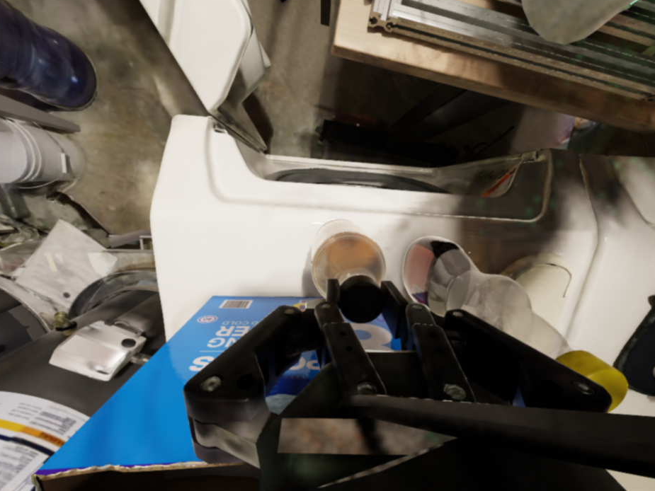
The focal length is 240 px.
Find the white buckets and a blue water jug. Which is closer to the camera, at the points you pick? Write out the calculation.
White buckets: pixel (44, 157), depth ≈ 95.2 cm
Blue water jug: pixel (33, 55), depth ≈ 80.4 cm
Depths: 80.4 < 95.2
Answer: blue water jug
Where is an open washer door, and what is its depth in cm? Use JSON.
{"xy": [218, 58], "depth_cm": 32.7}
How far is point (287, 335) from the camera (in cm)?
11.5
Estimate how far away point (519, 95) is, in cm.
40.6
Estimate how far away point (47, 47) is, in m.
0.849
